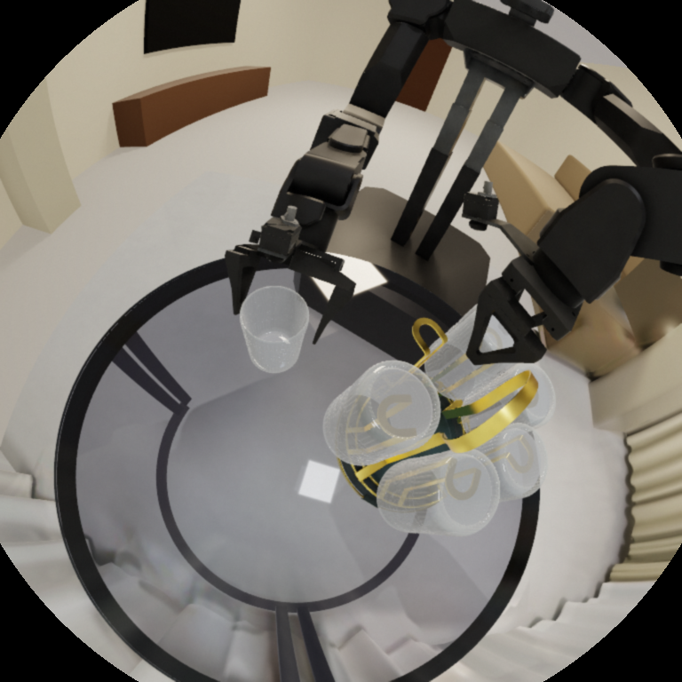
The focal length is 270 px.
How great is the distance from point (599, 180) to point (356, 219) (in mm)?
860

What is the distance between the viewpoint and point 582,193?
10.7 centimetres

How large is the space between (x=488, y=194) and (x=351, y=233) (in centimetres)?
69.6

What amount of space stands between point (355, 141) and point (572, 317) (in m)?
0.304

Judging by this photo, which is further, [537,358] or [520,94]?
[520,94]

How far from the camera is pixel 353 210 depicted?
0.909 meters

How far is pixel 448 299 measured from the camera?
78.2 centimetres

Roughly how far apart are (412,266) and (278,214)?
2.102 feet

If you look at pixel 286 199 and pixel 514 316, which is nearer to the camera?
pixel 514 316

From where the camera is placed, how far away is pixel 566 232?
123 millimetres

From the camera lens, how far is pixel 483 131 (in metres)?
0.467

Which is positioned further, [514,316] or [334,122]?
[334,122]

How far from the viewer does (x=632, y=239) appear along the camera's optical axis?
8.5 centimetres

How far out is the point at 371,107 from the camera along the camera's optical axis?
421 millimetres

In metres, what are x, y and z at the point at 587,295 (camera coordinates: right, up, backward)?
(0.162, 0.030, -0.126)

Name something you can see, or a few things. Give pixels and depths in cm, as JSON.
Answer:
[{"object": "gold cup rack", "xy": [493, 426], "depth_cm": 15.3}, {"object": "clear glass", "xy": [265, 322], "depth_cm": 36.7}]

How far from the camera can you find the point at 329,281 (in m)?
0.267

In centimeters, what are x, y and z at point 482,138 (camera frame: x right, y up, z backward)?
(35.1, 50.0, -48.2)
